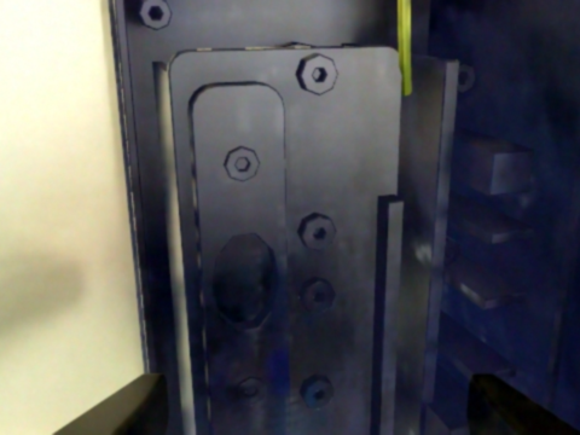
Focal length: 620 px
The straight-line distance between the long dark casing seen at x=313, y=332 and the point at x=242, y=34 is 7.0cm.
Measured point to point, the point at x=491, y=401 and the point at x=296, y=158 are 5.9cm apart.
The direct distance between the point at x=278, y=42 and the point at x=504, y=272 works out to 7.5cm.
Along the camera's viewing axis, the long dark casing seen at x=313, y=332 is 14.2cm out.
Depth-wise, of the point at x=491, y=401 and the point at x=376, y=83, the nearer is the point at x=491, y=401.
